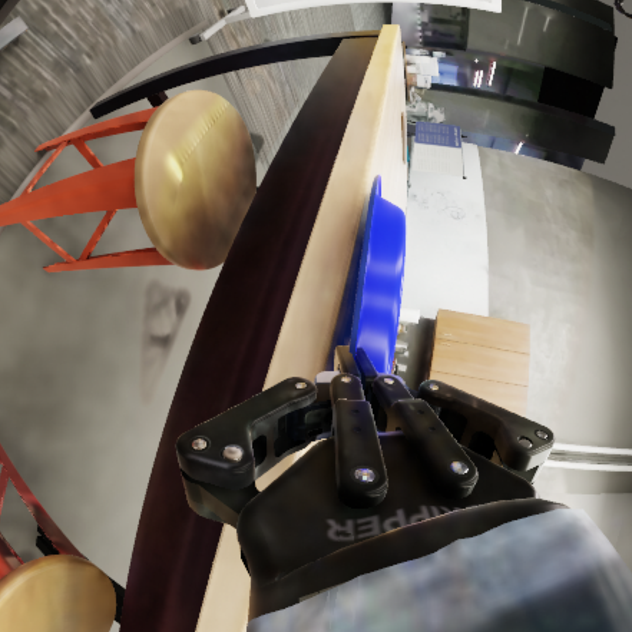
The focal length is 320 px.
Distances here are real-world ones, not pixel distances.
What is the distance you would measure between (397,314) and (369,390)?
0.188 feet

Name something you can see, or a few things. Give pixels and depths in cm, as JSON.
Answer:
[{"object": "stool", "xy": [75, 596], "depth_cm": 25.7}, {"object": "blue plate", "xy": [381, 334], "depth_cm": 17.3}]

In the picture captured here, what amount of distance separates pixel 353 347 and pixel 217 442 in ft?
0.291

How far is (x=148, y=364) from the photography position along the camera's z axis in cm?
130.4

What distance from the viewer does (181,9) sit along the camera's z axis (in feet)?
3.025

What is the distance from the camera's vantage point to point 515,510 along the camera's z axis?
0.034m

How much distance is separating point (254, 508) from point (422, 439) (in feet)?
0.161

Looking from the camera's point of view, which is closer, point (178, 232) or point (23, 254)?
point (178, 232)

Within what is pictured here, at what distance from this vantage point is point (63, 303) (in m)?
0.851

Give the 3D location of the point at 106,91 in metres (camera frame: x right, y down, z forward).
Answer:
(-0.742, -0.827, 0.788)

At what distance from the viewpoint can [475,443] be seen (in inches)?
4.44

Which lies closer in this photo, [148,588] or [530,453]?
[530,453]

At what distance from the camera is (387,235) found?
0.183 m

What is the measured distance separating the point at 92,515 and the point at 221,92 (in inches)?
85.61

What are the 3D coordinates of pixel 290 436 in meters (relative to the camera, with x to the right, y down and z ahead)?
(-0.010, 0.047, 0.119)

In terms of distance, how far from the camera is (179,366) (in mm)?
1530

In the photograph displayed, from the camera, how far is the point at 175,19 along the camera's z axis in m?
0.924

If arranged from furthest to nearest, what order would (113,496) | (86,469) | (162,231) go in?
(113,496), (86,469), (162,231)
